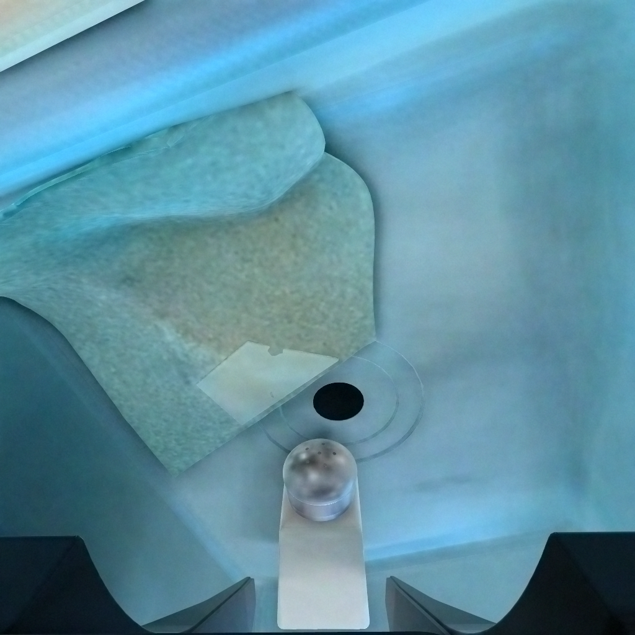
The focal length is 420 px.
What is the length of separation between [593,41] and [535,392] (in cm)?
10.2

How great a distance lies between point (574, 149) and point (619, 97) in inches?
0.52

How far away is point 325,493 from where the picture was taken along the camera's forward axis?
0.13 meters

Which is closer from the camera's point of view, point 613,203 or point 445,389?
point 613,203

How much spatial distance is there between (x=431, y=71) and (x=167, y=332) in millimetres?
98

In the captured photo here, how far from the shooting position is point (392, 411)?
0.499 feet

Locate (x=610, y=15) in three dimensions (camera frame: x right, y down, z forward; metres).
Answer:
(0.052, -0.053, 0.075)

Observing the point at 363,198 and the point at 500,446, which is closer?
the point at 363,198

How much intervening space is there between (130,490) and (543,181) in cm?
16.0

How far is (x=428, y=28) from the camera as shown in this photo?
63 millimetres

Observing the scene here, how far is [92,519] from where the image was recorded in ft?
0.42

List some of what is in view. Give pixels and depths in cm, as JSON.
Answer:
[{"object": "white salt shaker", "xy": [325, 492], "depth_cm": 13.2}, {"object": "cloth", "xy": [226, 316], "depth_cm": 12.4}]

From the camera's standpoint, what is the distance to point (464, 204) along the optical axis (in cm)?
10.9

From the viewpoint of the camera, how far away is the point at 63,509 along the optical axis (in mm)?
120

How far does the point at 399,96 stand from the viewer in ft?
0.30

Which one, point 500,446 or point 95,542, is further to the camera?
point 500,446

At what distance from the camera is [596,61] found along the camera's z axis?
83 mm

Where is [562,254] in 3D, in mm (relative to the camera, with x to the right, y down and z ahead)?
(65, -17, 111)
